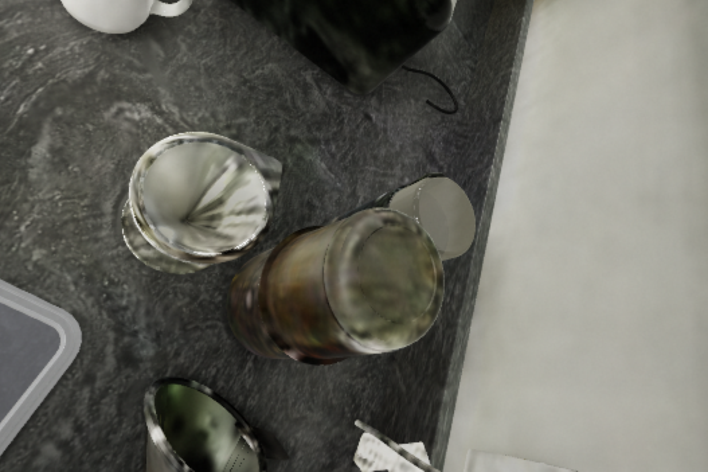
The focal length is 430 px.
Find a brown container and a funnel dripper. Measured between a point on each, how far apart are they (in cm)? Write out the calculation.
Brown container: at (382, 257), depth ≈ 28.9 cm
Funnel dripper: at (172, 201), depth ≈ 38.5 cm
Gap across the image ≈ 19.7 cm
Depth gap = 38.5 - 28.9 = 9.6 cm
Total distance = √(gap across the image² + depth gap²) = √(19.7² + 9.6²) = 21.9 cm
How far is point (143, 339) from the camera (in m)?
0.368
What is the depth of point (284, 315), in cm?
31.5
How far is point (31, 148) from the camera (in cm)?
35.6
